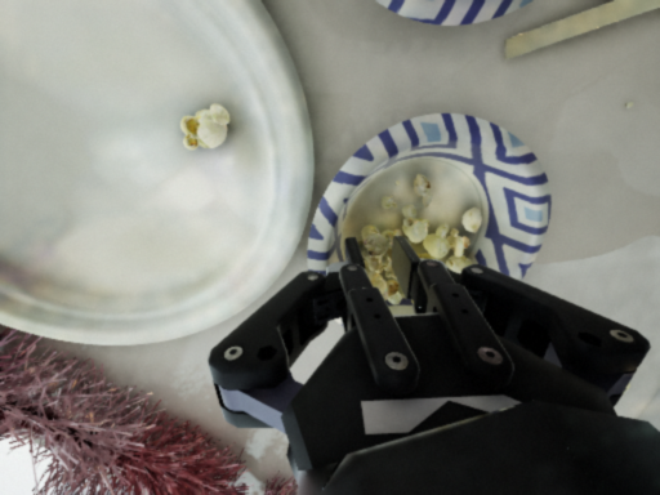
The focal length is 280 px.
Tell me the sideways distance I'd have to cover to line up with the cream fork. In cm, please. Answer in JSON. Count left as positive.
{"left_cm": -12.7}

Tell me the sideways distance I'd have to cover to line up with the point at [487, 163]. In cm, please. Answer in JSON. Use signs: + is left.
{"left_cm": -6.3}

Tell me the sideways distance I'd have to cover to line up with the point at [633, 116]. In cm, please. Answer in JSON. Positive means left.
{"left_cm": -18.4}

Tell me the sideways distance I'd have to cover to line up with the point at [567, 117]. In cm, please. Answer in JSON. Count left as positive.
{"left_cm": -13.2}

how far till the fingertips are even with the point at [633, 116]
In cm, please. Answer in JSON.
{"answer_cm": 5.2}

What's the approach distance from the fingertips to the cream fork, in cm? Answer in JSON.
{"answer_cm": 3.4}

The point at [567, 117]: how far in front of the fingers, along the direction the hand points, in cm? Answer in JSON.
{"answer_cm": 4.5}

